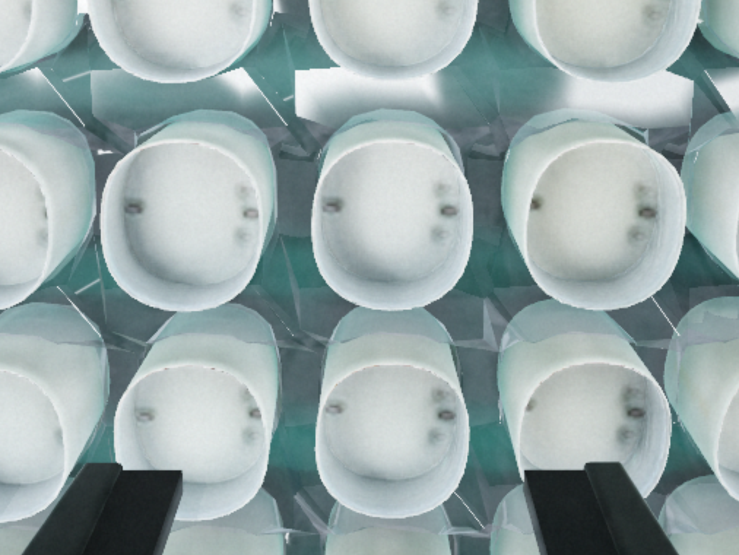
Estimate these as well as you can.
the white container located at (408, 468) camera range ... 0.20 m
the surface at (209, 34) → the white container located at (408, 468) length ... 0.09 m
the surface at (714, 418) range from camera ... 0.19 m
